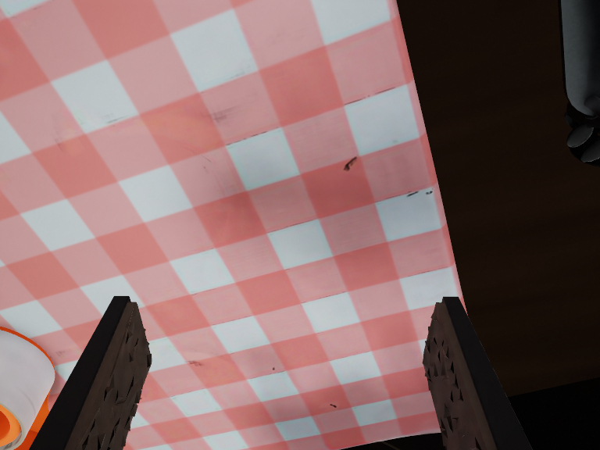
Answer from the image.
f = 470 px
### What's the camera's distance to point column 460, row 395? In inches, please. No need to be exact. Format: JSON
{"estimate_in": 4}

### how far away is point column 28, row 399 from the camera in this shot
In inches, please. No need to be exact. Format: JSON
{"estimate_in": 12}

### which is deeper point column 10, row 378 or point column 479, row 388
Format: JSON
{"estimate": "point column 10, row 378"}

### Has point column 60, row 416 got more than 6 inches of space between it and the camera? Format: JSON
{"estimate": false}

### Checking: how far is point column 494, row 380 from my camera right now? In inches, please. No need to be exact. Format: JSON
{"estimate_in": 4}

### Depth to point column 14, row 373, please. In inches, please. No need to be exact. Format: JSON
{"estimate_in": 12}

